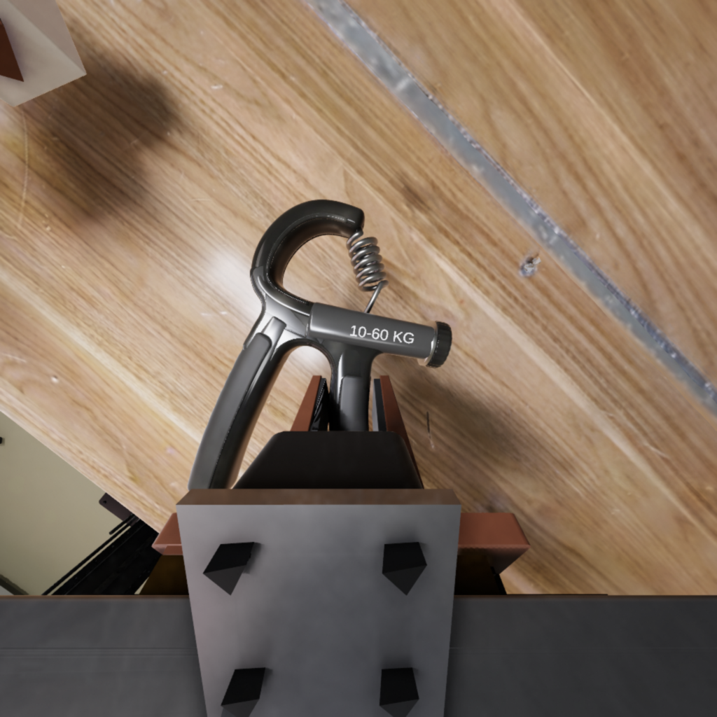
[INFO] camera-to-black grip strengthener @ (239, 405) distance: 0.101 meters
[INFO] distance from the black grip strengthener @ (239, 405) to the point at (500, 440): 0.233 meters
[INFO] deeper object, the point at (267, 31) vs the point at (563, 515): The point at (563, 515)
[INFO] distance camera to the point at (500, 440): 0.216 meters
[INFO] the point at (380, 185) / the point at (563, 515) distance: 0.365 meters
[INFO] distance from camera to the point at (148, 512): 0.228 meters
